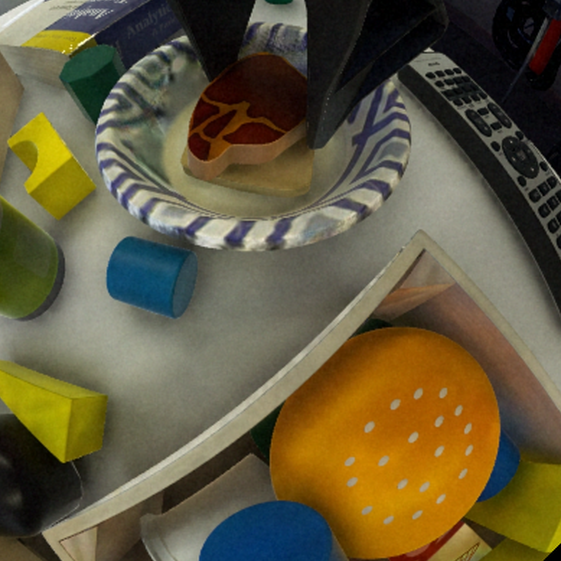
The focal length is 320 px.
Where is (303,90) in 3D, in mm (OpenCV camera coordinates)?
(15, -91, 135)

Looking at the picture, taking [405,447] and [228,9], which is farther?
[228,9]

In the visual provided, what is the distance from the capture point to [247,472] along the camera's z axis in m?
0.089

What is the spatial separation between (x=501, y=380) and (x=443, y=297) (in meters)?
0.038

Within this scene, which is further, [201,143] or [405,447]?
[201,143]

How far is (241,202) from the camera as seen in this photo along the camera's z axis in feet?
0.482

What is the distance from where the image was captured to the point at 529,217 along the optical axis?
136mm

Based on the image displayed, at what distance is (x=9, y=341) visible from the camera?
12.0 cm

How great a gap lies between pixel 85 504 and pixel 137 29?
295 millimetres

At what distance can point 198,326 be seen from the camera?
0.429 feet

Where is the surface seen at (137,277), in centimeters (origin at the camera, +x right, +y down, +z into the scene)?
(-5.1, 0.0, 10.7)

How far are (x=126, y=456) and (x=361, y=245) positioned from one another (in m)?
0.140

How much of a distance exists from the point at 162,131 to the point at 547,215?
0.220 meters

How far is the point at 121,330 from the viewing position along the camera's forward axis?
12.7 centimetres

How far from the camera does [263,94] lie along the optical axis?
129mm

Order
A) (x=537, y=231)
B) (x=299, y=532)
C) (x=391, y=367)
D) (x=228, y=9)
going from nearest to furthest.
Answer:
(x=299, y=532), (x=391, y=367), (x=228, y=9), (x=537, y=231)

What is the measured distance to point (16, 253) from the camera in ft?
0.310

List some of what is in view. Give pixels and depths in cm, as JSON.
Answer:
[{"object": "remote control", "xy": [531, 196], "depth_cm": 13.5}, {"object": "toy steak", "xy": [240, 104], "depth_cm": 12.4}]
